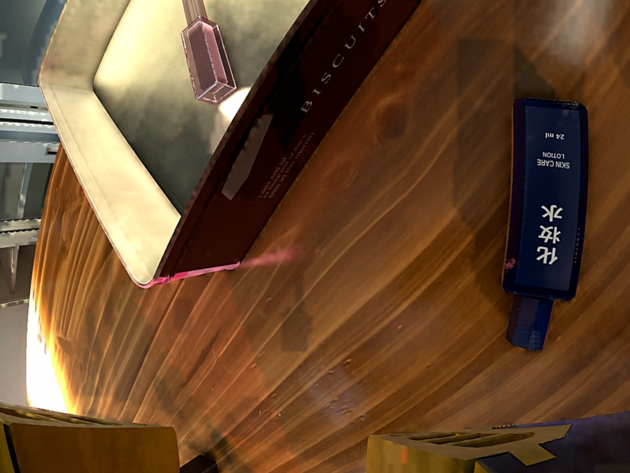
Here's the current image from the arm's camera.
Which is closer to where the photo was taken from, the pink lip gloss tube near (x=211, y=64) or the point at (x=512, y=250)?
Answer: point at (x=512, y=250)
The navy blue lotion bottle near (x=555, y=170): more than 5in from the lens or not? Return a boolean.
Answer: False
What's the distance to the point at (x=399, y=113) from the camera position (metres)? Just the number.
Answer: 0.142
